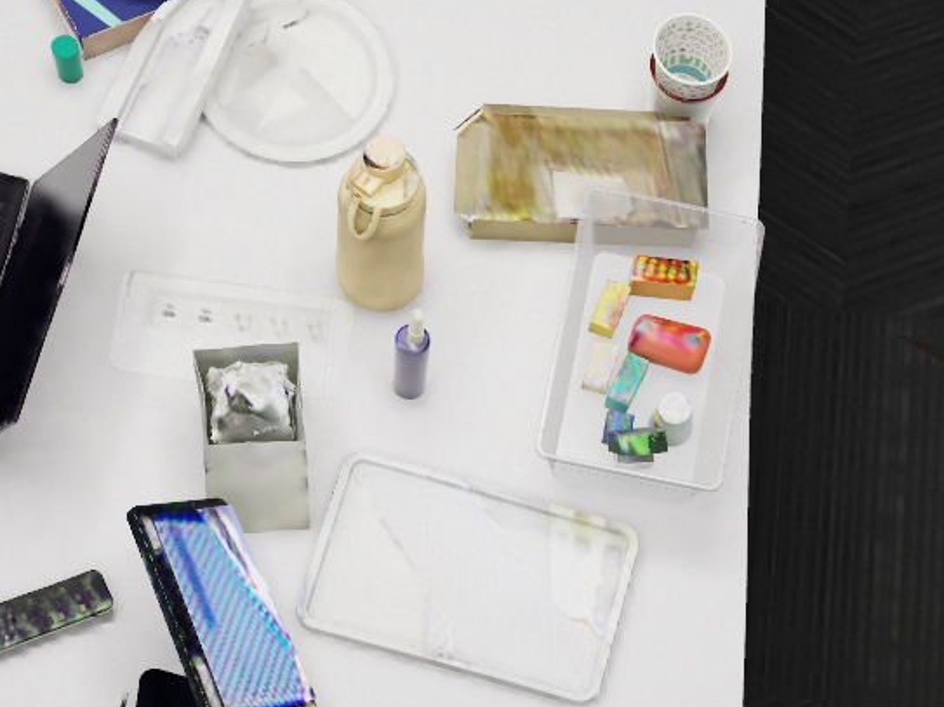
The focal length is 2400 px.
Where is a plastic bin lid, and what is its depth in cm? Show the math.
Location: (520, 627)
Endpoints: (318, 535), (620, 619)
Span in the image = sqrt((620 - 318)^2 + (619 - 535)^2) = 313 px
Actual span ≈ 33.2 cm
Distance = focal length * actual span / span in the image = 2400 * 33.2 / 313 = 254.6 cm
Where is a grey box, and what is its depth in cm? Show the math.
Location: (252, 464)
Endpoints: (245, 345), (259, 532)
Span in the image = sqrt((259 - 245)^2 + (532 - 345)^2) = 188 px
Actual span ≈ 20.2 cm
Distance = focal length * actual span / span in the image = 2400 * 20.2 / 188 = 257.9 cm
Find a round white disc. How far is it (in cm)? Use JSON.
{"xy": [324, 47], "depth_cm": 274.2}
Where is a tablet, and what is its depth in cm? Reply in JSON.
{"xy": [178, 544], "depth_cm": 236.8}
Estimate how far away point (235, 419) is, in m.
2.446
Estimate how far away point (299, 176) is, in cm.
268.8
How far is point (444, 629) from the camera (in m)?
2.540
